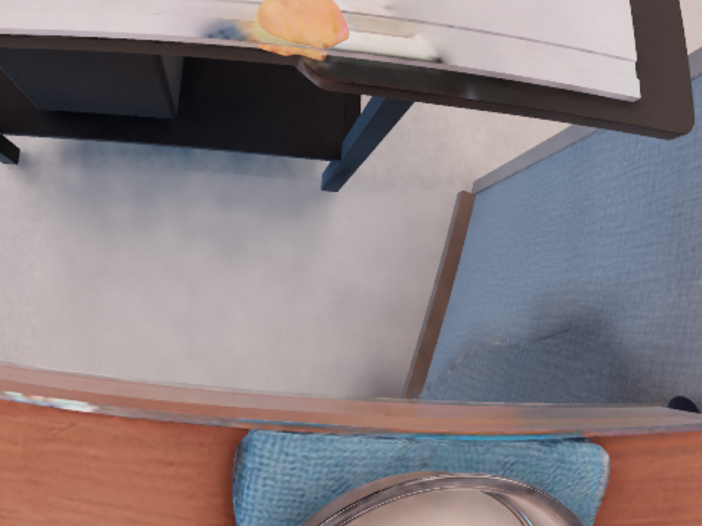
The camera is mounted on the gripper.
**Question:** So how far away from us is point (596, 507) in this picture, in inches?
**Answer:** In this image, the depth of point (596, 507) is roughly 7.1 inches.

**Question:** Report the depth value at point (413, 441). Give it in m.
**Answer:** The distance between the lens and point (413, 441) is 0.174 meters.

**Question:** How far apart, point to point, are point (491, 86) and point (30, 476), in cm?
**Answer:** distance from point (491, 86) to point (30, 476) is roughly 18.4 centimeters

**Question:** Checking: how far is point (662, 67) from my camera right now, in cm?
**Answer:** The range from the camera to point (662, 67) is 21.7 centimeters.

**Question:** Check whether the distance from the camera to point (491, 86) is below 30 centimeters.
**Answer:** Yep.

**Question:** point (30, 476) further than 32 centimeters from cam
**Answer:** Nope.

